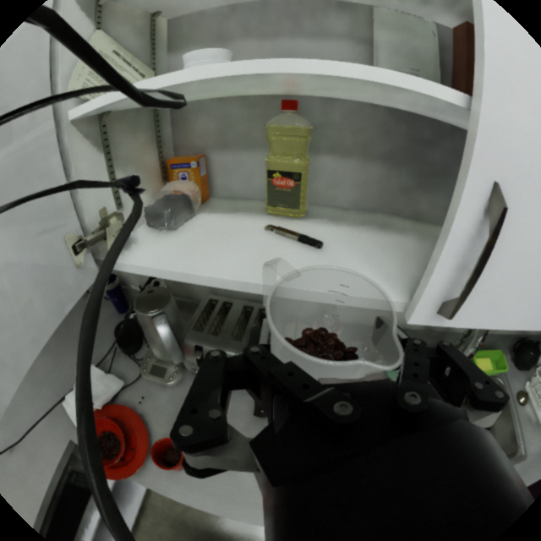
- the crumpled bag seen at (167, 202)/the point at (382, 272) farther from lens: The crumpled bag seen at (167, 202)
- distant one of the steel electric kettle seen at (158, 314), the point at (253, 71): The steel electric kettle seen at (158, 314)
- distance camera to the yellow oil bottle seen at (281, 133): 15.0 inches
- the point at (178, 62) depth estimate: 15.1 inches
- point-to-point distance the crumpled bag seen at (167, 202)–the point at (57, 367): 34.8 inches
